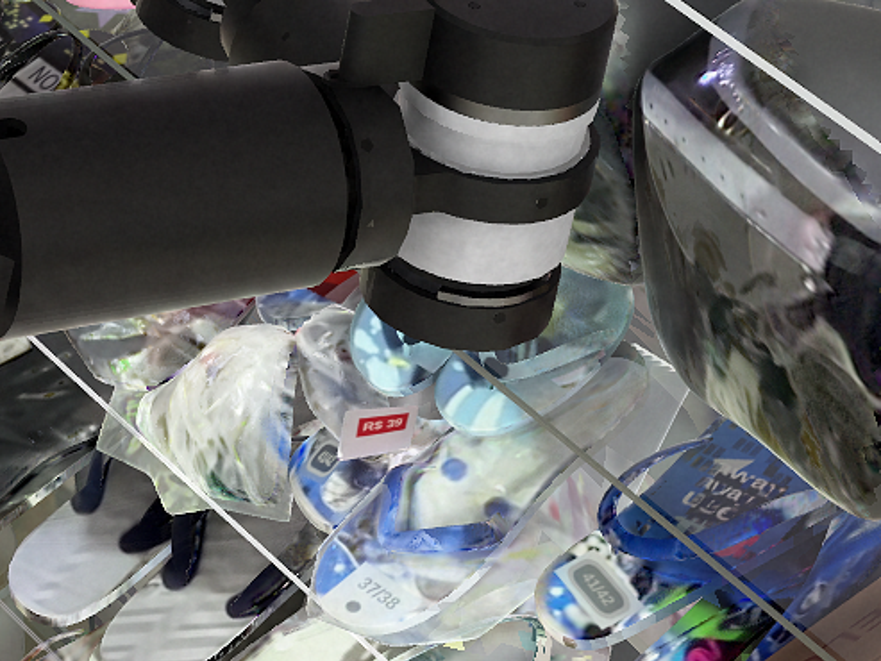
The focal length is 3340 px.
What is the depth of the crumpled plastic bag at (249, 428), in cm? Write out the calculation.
Physical size ≈ 10.5 cm
Opposite edges: (206, 345), (291, 508)
Apparent size = √((291 − 206)² + (508 − 345)²) = 184 px
Depth = focal length × physical size / apparent size = 3340 × 10.5 / 184 = 190.6 cm
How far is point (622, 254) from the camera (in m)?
1.556
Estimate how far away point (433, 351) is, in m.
1.861
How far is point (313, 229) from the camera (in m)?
1.156
